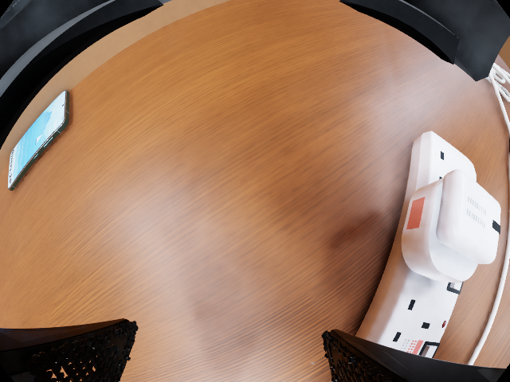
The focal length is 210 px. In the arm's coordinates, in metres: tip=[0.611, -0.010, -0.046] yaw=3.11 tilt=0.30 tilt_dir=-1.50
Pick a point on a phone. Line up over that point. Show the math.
Phone: at (46, 127)
Where the gripper would land: (236, 310)
Gap right in the picture ≈ -0.235 m
Gap up in the picture ≈ 0.156 m
Picture right, in the arm's axes = (cos(yaw), sin(yaw)) = (cos(3.11), sin(3.11)) = (-1.000, 0.032)
Picture up, in the arm's axes = (-sin(yaw), cos(yaw)) = (-0.032, -1.000)
Move = gap right * picture right + gap up * picture up = -0.235 * (-1.000, 0.032) + 0.156 * (-0.032, -1.000) = (0.230, -0.164) m
Target = tip + move = (0.611, -0.010) + (0.230, -0.164) = (0.841, -0.174) m
Distance to move = sqrt(0.230^2 + (-0.164)^2) = 0.282 m
Lined up before moving (within 0.02 m)? 0.282 >= 0.02, so no
